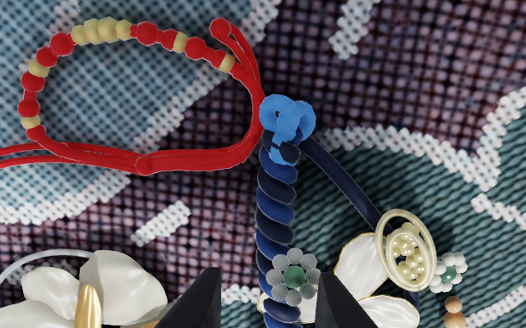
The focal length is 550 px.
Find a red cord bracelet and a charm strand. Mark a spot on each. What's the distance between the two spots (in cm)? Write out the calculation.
Red cord bracelet: at (78, 152), depth ≈ 13.3 cm
Charm strand: at (445, 271), depth ≈ 13.4 cm
Offset in the image plane ≈ 9.4 cm
Depth offset = 13.4 − 13.3 = 0.1 cm
Straight-line distance = √(offset in the image plane² + depth offset²) = √(9.4² + 0.1²) = 9.4 cm
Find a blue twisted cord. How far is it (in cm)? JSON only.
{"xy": [270, 192], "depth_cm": 12.8}
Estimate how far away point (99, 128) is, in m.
0.135
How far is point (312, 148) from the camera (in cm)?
12.9
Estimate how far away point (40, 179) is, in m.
0.141
